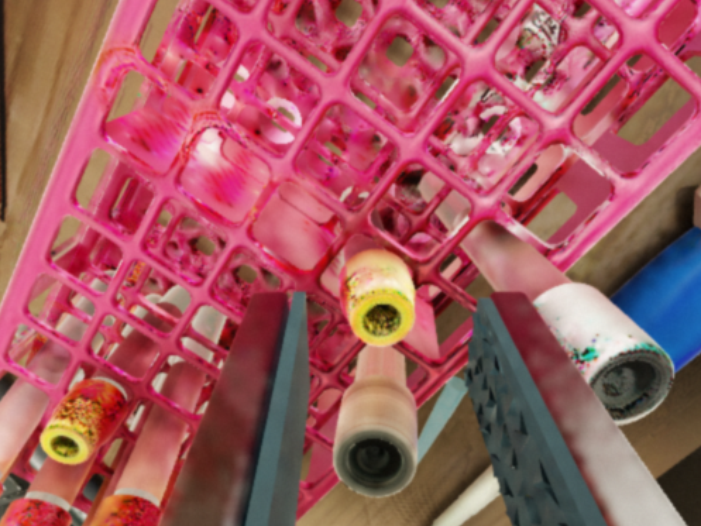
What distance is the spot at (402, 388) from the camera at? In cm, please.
10.0 cm

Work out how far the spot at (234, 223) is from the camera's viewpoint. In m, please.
0.116 m

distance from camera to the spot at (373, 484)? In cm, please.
8.9 cm

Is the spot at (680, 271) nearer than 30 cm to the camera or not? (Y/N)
Y

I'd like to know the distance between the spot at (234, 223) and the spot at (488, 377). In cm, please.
6.9 cm

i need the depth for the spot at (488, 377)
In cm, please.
7.4 cm

